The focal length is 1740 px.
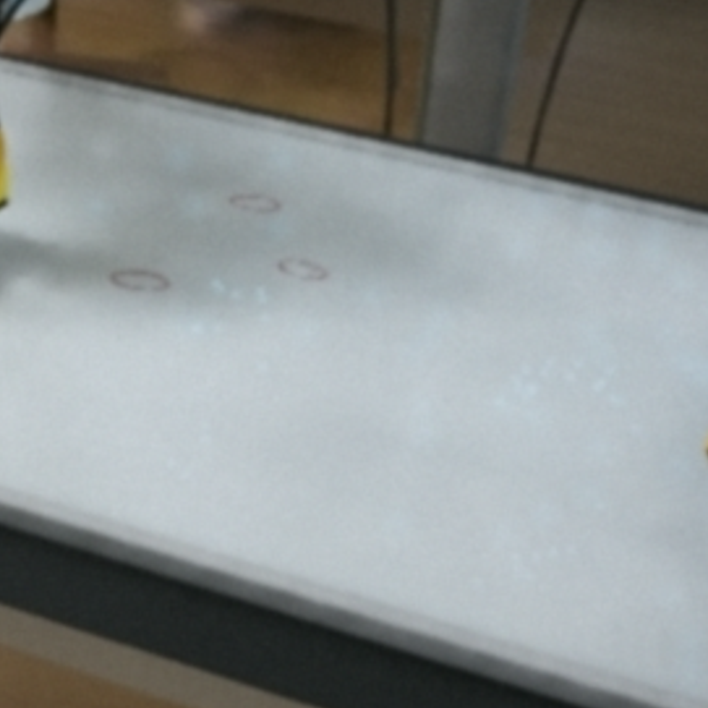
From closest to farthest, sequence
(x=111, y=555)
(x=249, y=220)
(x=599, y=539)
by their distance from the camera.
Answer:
(x=111, y=555) < (x=599, y=539) < (x=249, y=220)

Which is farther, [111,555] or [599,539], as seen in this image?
[599,539]

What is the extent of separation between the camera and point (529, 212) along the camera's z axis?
4.237ft

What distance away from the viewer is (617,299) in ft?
3.862

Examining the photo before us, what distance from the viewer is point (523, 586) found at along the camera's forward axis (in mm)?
868

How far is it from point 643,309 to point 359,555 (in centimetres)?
37.3

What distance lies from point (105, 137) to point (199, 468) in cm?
47.4

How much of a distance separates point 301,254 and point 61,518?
37.0 centimetres

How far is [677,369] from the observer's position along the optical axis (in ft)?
3.598

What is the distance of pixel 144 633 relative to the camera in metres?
0.808

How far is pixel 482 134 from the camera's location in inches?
81.72

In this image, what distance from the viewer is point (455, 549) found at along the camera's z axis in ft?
2.914

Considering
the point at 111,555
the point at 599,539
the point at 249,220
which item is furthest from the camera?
the point at 249,220

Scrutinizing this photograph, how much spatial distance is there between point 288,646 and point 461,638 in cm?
7.9

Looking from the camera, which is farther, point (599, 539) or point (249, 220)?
point (249, 220)

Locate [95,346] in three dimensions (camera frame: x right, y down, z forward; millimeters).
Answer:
(-153, -4, 1026)

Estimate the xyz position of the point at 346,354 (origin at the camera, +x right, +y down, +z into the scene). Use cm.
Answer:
(-0.5, 0.0, 105.8)

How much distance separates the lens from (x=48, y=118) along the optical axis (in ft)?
4.408

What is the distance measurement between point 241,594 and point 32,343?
25.4cm

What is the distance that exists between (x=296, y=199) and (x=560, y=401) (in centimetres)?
30.5

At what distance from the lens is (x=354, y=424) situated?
985 mm

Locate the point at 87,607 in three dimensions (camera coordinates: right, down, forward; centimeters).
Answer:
(-12.5, 11.9, 81.9)
